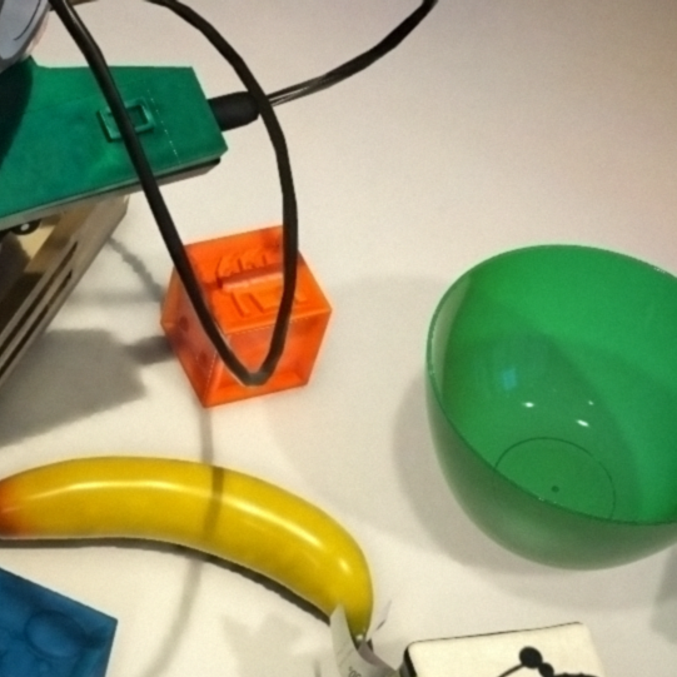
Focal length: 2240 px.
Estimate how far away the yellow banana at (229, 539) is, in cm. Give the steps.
Real size ~ 15.6 cm
Edge pixels: (14, 474), (371, 583)
Size in pixels = sqrt((371 - 14)**2 + (583 - 474)**2) = 373 px
Depth = focal length * real size / size in pixels = 2240 * 15.6 / 373 = 93.7 cm
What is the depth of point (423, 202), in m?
1.121
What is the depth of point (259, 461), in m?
1.002
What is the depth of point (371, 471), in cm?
100.9
